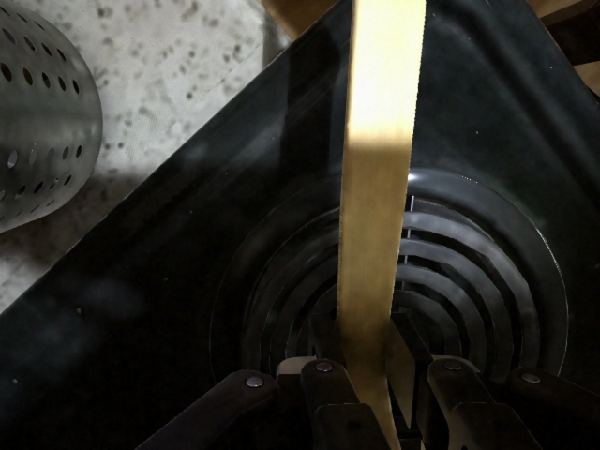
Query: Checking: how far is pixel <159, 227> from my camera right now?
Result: 0.218 metres
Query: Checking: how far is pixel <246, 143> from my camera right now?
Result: 0.212 metres
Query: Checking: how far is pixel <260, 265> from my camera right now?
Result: 0.228 metres
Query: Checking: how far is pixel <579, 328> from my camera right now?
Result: 0.249 metres
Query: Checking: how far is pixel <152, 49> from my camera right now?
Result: 0.249 metres
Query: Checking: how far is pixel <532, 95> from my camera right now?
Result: 0.217 metres
